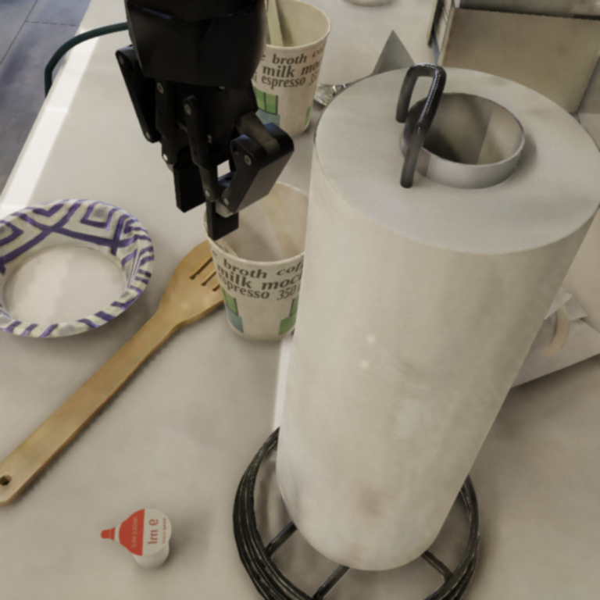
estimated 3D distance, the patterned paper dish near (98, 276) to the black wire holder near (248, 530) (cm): 27
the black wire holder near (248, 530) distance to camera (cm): 49
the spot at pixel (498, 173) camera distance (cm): 26
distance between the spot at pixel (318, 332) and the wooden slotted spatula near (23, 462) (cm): 31
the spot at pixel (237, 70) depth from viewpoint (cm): 38
